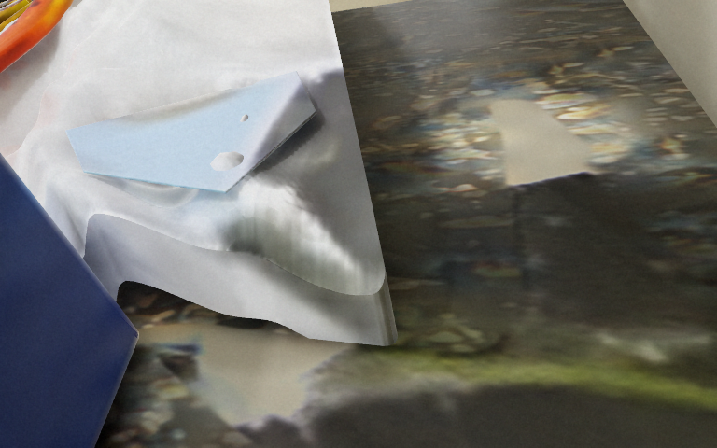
Q1. Which one is farther, camera-wise: the light blue card at pixel (x=150, y=154) or pixel (x=386, y=179)?
A1. Pixel (x=386, y=179)

Q2. Can you tell me which is farther away, pixel (x=699, y=423) or pixel (x=557, y=274)?
A2. Pixel (x=557, y=274)

Q3. distance camera pixel (x=126, y=231)
A3. Approx. 20.6cm

